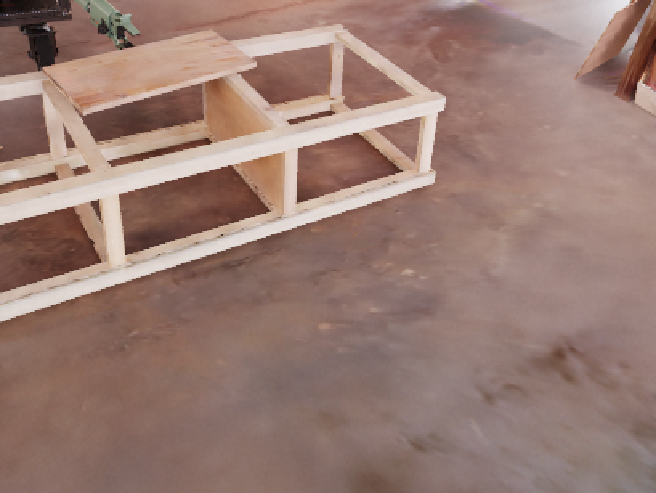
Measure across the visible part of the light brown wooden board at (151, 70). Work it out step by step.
Actual size ≈ 51.7 cm
Opposite edges: (61, 91), (240, 50)
Size in pixels = √((240 - 61)² + (91 - 50)²) = 184 px
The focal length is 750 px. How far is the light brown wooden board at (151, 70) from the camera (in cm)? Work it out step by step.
Depth = focal length × actual size / size in pixels = 750 × 51.7 / 184 = 210.7 cm
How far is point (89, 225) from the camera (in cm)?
194.9
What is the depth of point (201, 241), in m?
1.92
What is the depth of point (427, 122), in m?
2.23
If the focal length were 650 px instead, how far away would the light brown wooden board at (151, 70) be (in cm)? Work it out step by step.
Depth = focal length × actual size / size in pixels = 650 × 51.7 / 184 = 182.6 cm
